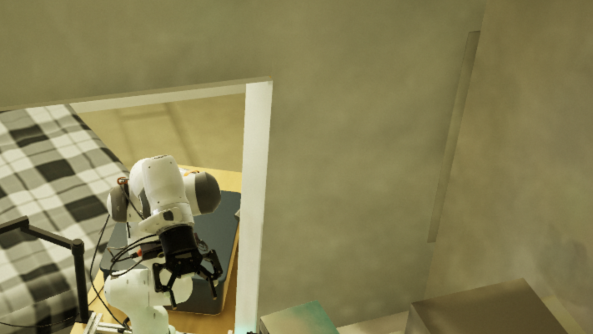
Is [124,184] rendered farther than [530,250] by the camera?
Yes

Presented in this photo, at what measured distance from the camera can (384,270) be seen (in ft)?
8.018

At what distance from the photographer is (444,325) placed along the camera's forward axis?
168.0cm

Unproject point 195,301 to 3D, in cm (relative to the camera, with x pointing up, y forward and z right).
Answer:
(-45.7, 302.5, -34.4)

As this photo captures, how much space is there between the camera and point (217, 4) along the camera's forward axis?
178.5 centimetres

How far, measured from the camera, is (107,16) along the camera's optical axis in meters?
1.717

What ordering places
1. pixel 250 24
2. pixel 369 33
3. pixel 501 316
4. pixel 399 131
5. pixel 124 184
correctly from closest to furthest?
1. pixel 501 316
2. pixel 250 24
3. pixel 369 33
4. pixel 399 131
5. pixel 124 184

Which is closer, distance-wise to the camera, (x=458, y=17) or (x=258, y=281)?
(x=458, y=17)

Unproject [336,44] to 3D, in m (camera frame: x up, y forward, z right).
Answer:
(0.272, 1.944, 0.089)

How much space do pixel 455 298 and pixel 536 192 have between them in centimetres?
36.3

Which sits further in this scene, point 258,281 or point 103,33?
point 258,281

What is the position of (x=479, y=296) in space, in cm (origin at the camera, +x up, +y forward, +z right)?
(-25.7, 175.1, 36.6)

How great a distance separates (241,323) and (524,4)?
1.178 meters

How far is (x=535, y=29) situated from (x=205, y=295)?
5.194 ft

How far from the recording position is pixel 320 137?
2.084m

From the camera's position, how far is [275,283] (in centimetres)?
232.1

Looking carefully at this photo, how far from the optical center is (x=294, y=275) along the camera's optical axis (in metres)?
2.328

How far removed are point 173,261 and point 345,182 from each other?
511 mm

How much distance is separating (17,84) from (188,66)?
34.1cm

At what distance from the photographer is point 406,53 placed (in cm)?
202.6

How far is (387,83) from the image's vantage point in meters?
2.060

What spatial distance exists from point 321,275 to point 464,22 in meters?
0.781

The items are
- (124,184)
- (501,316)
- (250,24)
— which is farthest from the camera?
(124,184)
